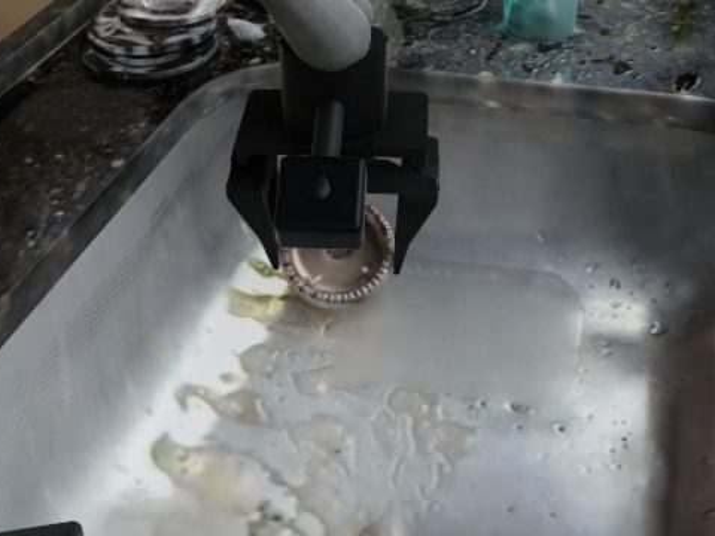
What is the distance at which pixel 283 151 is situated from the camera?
0.557 meters

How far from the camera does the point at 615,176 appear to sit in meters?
0.635

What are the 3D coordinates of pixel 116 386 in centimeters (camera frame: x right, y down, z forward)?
(-12.8, 6.3, 55.7)

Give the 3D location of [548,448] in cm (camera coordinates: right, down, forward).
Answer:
(10.0, 9.5, 55.9)

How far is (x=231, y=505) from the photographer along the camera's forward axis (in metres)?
0.529

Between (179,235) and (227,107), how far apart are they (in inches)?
3.47

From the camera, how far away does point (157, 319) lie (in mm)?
598

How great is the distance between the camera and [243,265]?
0.675 metres

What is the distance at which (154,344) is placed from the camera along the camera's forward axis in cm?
59.1

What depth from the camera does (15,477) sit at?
1.569 ft

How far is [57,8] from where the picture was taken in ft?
2.237

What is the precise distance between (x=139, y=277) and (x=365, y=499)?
17.3 cm

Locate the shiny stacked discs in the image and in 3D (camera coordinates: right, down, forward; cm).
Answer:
(102, 30), at (-16.1, -15.0, 66.0)

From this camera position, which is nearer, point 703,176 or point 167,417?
point 167,417

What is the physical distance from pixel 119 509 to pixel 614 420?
263mm

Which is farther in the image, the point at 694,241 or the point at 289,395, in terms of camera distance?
the point at 694,241

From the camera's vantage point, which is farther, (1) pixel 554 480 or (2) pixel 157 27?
(2) pixel 157 27

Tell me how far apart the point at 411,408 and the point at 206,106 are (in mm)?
217
